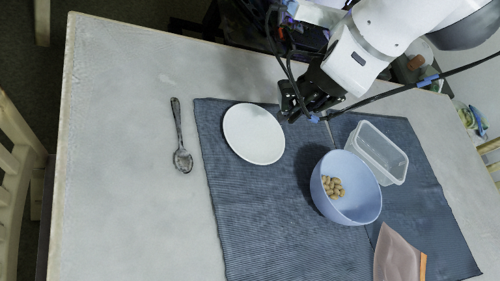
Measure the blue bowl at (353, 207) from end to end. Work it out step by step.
True size ~ 15.1 cm
Edges: (318, 162), (375, 219)
Size in pixels = sqrt((375 - 318)**2 + (219 - 162)**2) = 81 px
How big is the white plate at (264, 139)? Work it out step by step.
True size ~ 13.8 cm
Edges: (229, 109), (278, 158)
Size in pixels = sqrt((278 - 229)**2 + (158 - 109)**2) = 69 px
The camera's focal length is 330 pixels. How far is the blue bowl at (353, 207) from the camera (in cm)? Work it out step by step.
Depth = focal length * true size / size in pixels = 330 * 15.1 / 81 = 61.5 cm
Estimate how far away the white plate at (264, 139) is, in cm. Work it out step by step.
Depth = focal length * true size / size in pixels = 330 * 13.8 / 69 = 66.0 cm
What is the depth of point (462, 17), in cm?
41.6
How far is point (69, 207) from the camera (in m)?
0.45
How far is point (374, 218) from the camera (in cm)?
61.2
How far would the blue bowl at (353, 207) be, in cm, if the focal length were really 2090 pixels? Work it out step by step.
Depth = focal length * true size / size in pixels = 2090 * 15.1 / 81 = 389.6 cm
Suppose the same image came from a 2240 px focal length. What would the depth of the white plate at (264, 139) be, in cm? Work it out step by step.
Depth = focal length * true size / size in pixels = 2240 * 13.8 / 69 = 448.0 cm
